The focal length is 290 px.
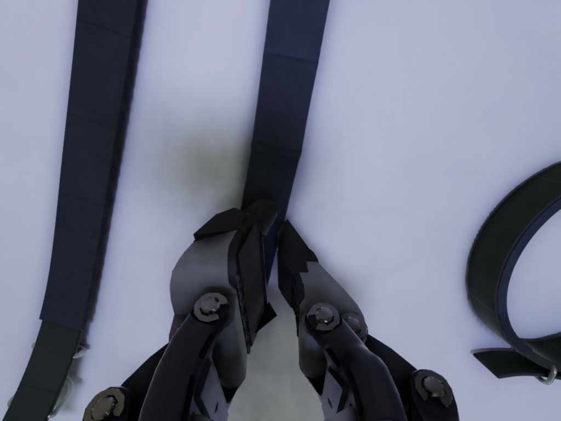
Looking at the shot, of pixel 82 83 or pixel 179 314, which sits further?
pixel 82 83

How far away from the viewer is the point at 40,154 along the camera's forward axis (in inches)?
4.93

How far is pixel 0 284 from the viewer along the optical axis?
14.5 centimetres

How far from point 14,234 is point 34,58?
0.265 feet

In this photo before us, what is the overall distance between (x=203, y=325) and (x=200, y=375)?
11mm

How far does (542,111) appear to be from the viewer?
0.128 m

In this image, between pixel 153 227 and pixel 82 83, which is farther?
pixel 153 227

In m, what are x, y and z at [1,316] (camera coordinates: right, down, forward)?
(-0.147, 0.056, 0.150)

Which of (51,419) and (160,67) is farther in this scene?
(51,419)

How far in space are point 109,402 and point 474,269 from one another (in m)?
0.160

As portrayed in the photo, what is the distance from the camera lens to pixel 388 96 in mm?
123

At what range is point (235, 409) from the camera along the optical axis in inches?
7.03

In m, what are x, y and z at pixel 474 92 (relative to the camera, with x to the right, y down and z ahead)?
(0.084, -0.051, 0.124)

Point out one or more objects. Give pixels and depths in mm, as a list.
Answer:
- coiled black dog collar (525, 200): 130 mm
- straight black dog collar (81, 240): 132 mm

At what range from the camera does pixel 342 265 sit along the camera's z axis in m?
0.149

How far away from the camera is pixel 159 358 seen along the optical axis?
0.083m

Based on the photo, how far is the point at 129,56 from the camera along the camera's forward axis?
10.9 centimetres

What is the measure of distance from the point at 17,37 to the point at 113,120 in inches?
1.84
